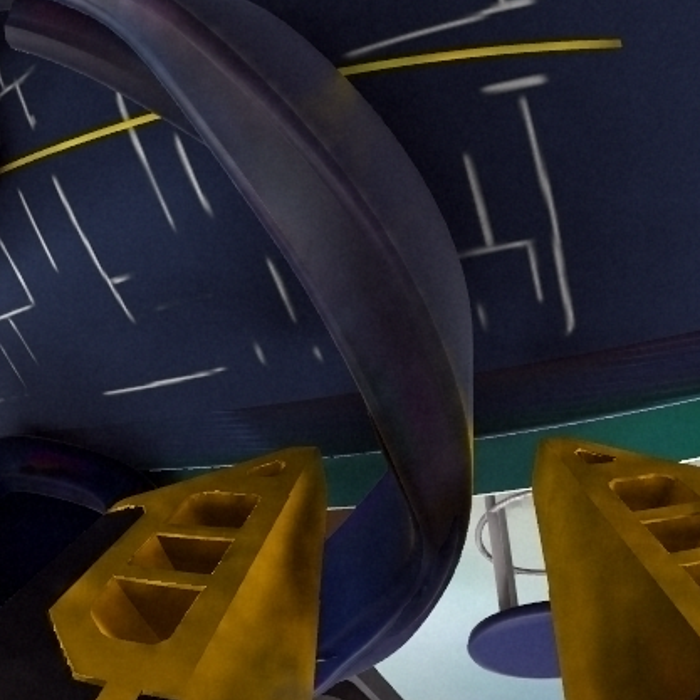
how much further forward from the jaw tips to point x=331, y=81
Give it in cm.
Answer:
The fingertips would come level with point x=331, y=81 after a forward move of 1.1 centimeters.
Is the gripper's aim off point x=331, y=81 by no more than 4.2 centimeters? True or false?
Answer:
false
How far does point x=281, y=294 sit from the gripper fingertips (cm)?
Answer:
The gap between the jaw tips and point x=281, y=294 is about 4.8 centimeters.
